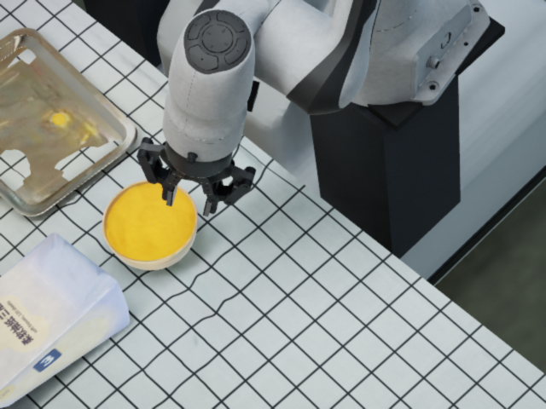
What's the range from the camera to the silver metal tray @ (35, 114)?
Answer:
I'd estimate 2.6 m.
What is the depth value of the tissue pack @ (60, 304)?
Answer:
2.3 m.
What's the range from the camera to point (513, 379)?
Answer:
The camera is 2.3 m from point (513, 379).
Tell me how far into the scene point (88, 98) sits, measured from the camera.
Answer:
Somewhere near 2.5 m.
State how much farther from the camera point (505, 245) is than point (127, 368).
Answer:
Point (505, 245) sits 0.9 m further back.
